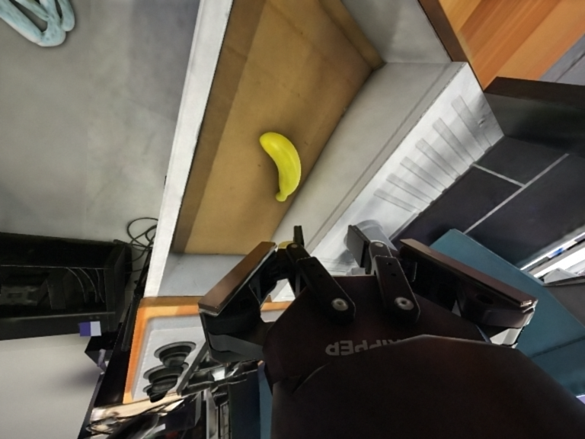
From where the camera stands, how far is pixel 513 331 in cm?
7.5

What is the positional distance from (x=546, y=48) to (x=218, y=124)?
0.274 metres

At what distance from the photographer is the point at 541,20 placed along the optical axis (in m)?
0.126

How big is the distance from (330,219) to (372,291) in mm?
130

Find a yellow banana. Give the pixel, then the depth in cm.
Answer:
(273, 143), 19.4 cm

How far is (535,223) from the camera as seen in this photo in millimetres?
162

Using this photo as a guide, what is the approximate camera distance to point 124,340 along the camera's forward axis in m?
0.337

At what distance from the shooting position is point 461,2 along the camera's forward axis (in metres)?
0.106

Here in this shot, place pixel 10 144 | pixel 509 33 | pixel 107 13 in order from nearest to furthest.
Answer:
pixel 509 33 → pixel 107 13 → pixel 10 144

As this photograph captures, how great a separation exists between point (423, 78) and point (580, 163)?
0.474ft

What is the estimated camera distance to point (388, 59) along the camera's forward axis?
0.185 metres

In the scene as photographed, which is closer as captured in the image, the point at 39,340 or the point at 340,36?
the point at 340,36

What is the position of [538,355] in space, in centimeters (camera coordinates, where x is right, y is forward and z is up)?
(16.9, 12.5, -9.3)

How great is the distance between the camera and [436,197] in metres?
0.228

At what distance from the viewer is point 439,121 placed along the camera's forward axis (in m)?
0.157

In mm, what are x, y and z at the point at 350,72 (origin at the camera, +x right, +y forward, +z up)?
(63, 199, 161)

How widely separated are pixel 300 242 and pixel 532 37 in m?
0.224
